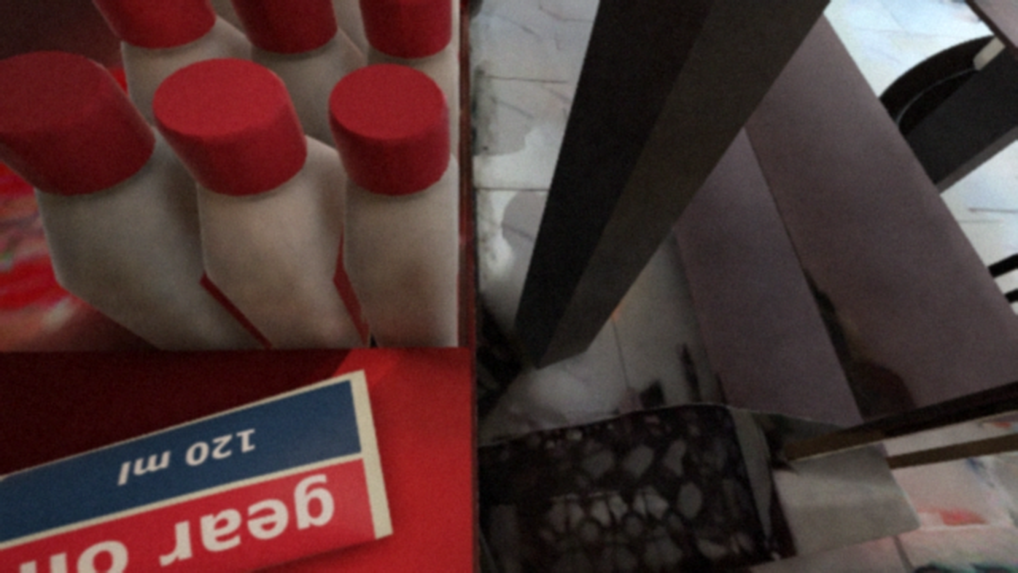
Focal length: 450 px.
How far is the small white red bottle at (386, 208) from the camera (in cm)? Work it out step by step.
Real size ≈ 3.5 cm
Endpoints: (343, 213), (457, 200)
Size in the image = √((457 - 343)² + (213 - 200)²) = 115 px
Depth = focal length × real size / size in the image = 450 × 3.5 / 115 = 13.7 cm
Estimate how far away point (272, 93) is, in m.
0.110
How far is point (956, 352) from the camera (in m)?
0.688
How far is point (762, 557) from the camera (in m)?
0.679
